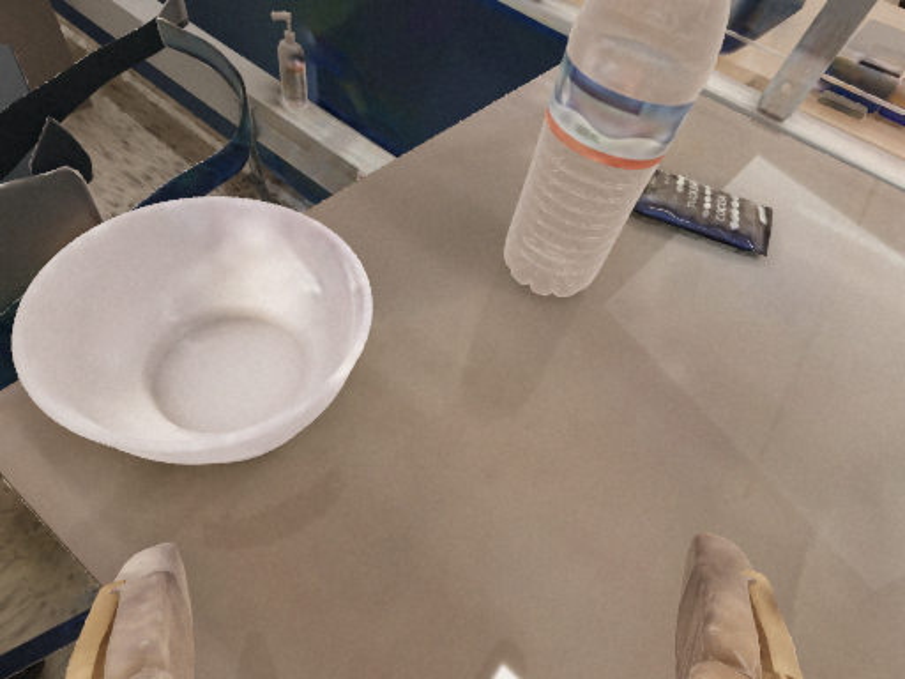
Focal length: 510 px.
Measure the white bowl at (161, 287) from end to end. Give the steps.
Physical size ≈ 12.9 cm
Edges: (38, 274), (346, 376)
Size in pixels = √((346 - 38)² + (376 - 274)²) = 324 px
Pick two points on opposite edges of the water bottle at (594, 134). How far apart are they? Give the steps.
Physical size ≈ 6.0 cm
Edges: (544, 119), (664, 156)
Size in pixels = √((664 - 544)² + (156 - 119)²) = 126 px
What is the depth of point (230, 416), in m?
0.231
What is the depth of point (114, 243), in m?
0.223
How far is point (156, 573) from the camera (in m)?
0.113
